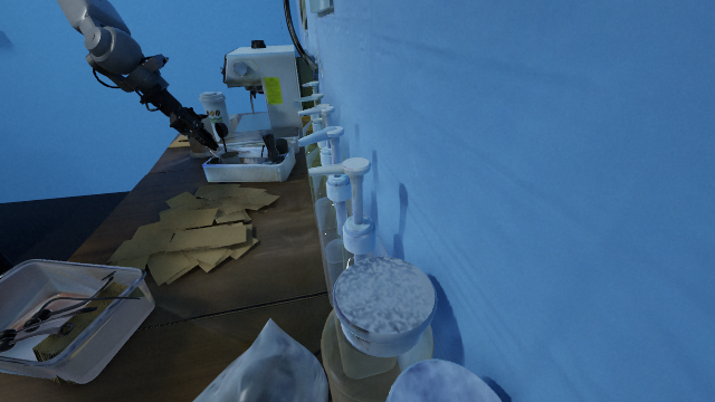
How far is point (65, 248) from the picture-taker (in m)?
1.758

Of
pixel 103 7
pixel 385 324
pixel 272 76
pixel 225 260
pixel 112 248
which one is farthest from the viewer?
pixel 272 76

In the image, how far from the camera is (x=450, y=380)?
0.156 meters

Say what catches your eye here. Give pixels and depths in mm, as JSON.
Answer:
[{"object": "brown cardboard sleeve", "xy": [236, 192], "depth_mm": 777}, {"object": "card", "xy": [161, 268], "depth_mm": 551}, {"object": "black tamper", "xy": [268, 139], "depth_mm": 791}]

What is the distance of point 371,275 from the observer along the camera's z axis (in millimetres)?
225

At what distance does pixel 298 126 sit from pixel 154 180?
1.660ft

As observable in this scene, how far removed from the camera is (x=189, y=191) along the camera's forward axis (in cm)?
81.2

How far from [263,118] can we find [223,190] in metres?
0.542

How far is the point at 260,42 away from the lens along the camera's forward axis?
1.073 m

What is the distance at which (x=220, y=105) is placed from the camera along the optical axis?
3.510 ft

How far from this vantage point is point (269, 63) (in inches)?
37.20

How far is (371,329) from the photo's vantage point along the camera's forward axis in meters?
0.185

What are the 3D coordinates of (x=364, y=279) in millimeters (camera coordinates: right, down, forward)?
(6, 62, 221)

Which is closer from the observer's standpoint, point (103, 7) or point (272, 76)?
point (103, 7)

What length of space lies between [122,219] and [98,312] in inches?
15.50

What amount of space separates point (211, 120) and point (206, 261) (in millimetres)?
734

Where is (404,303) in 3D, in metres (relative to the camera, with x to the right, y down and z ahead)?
(0.034, 0.074, 0.203)

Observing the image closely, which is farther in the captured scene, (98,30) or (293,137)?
(293,137)
